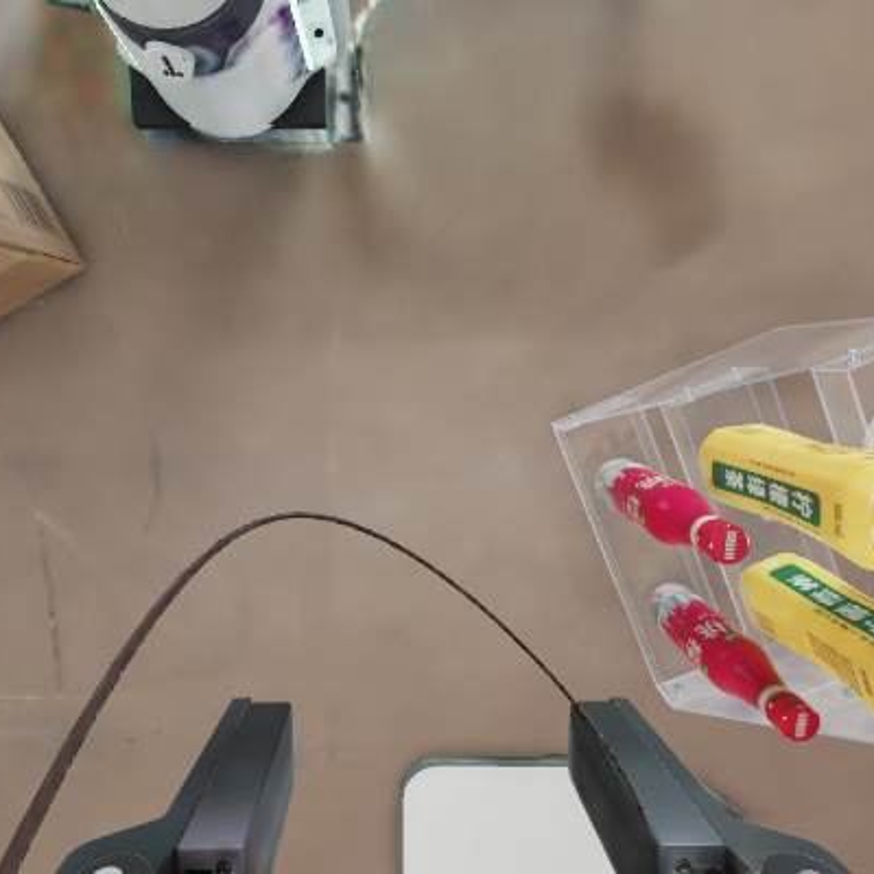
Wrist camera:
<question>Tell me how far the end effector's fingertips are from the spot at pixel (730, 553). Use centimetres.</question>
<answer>Roughly 30 cm.</answer>
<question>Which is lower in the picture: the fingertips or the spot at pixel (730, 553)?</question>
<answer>The fingertips.</answer>
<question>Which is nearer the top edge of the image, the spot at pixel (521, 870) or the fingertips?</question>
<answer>The fingertips.</answer>
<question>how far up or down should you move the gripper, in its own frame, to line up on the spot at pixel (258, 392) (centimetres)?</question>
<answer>Up: 10 cm.</answer>
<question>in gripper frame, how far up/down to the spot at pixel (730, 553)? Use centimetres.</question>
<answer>Down: 1 cm.</answer>
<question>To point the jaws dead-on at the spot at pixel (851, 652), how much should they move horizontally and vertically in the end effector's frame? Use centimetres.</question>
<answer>Right: 29 cm / down: 7 cm.</answer>
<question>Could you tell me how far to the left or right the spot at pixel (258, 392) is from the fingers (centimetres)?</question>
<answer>Left: 14 cm.</answer>
